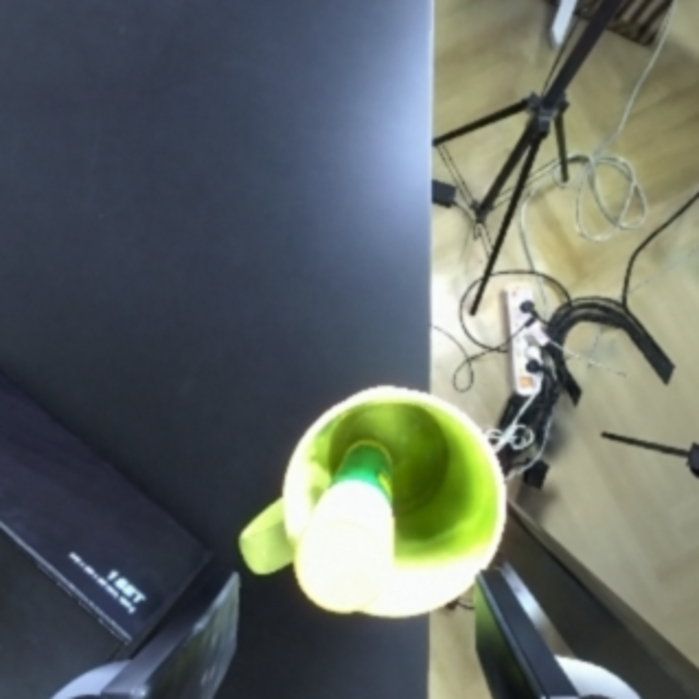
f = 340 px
> How distant is the spot at x=356, y=695 from the black box at pixel x=139, y=570?
6.2 inches.
> Is the spot at x=391, y=277 less than 12 inches from the camera? Yes or no?
Yes.
> What is the depth value of the black box at pixel x=139, y=570?
7.2 inches.
> Measured from the camera, is the spot at x=434, y=505 farther than the spot at x=285, y=367? Yes or no?
No.
> Tell me how far into the scene the spot at x=139, y=9 sits, measured from the camera.
10.5 inches.
> Is the spot at x=356, y=695 farther from the camera than the spot at x=3, y=202? Yes or no?
No.
> Let me check the distance from the spot at x=139, y=9 to the spot at x=391, y=277.
10.6 inches.
